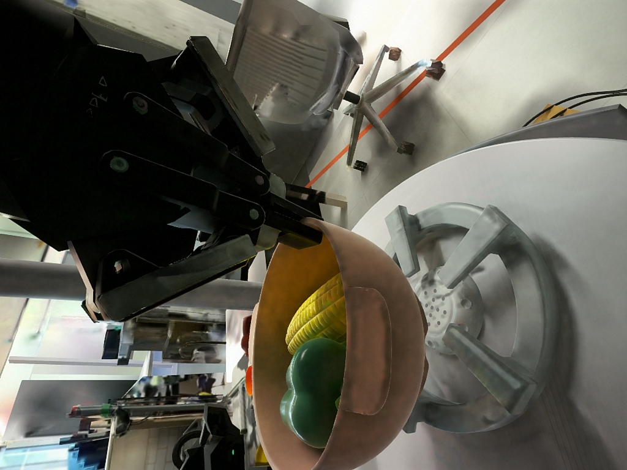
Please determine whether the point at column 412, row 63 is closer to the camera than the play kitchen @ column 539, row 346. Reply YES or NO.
NO.
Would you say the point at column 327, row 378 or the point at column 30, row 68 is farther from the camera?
point at column 327, row 378
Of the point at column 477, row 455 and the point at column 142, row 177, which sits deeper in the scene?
point at column 477, row 455
